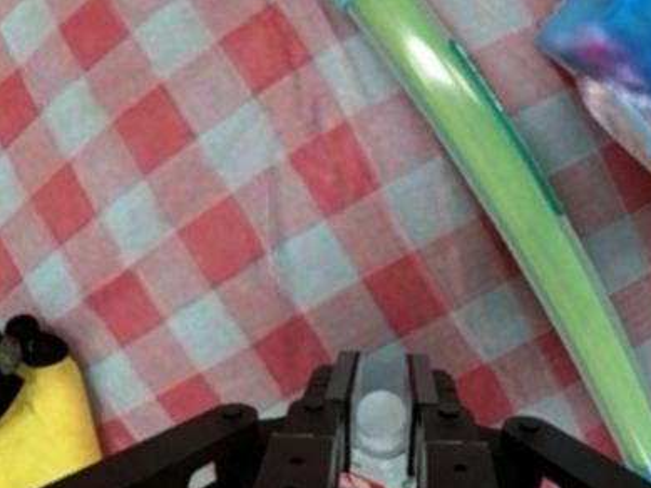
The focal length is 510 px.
Where along the depth axis is point x=636, y=49, counting from the camera, in cm? Return JSON. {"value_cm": 15.1}
Estimate depth: point x=69, y=440. [cm] Return JSON. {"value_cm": 22.9}
Which one is more distant from the lens: point x=461, y=421 or point x=87, y=448? Return JSON. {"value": "point x=87, y=448"}
I'm wondering how far point x=504, y=468 is from point x=636, y=49. [cm] Return JSON. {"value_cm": 14.9}
Depth reading at point x=571, y=0, in cm? Return JSON. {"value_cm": 17.5}
